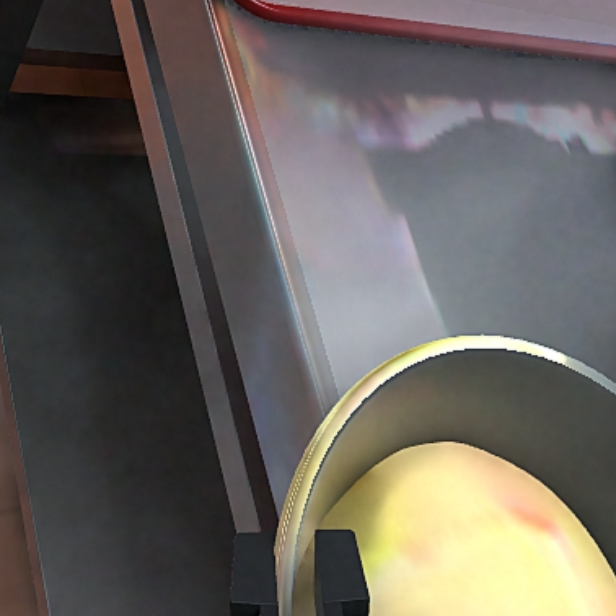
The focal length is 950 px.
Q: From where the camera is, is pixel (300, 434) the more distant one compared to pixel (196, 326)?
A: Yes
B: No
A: B
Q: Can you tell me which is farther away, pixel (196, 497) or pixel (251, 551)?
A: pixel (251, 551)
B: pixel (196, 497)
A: B
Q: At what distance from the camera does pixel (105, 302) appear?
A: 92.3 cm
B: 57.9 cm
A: A
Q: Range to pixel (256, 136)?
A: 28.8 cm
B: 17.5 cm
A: A
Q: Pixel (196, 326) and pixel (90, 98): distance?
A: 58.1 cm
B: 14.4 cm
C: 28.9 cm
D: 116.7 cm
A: A
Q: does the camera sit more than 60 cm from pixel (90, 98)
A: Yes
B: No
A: A
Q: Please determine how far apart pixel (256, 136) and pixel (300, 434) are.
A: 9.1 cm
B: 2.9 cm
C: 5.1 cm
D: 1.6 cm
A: A
